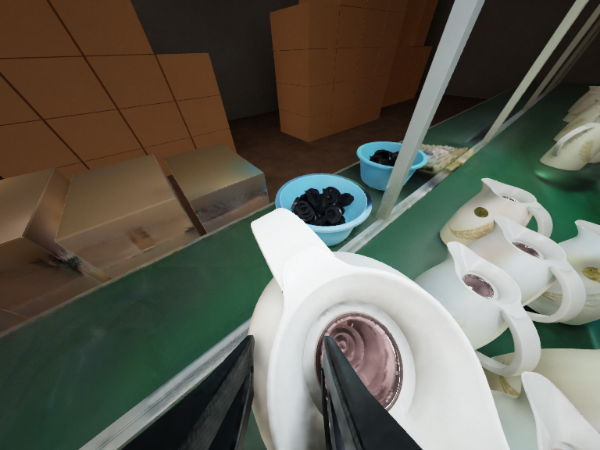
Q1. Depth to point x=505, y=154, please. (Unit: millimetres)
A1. Somewhere near 1053 millimetres.

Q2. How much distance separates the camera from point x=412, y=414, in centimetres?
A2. Approximately 7.7 centimetres.

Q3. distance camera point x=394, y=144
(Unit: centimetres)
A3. The camera is 85.1 centimetres from point x=394, y=144.

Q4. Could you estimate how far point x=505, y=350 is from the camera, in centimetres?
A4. That's 37.7 centimetres.

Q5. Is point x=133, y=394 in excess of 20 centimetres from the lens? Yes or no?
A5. Yes

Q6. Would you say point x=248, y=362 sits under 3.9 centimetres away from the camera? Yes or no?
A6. No

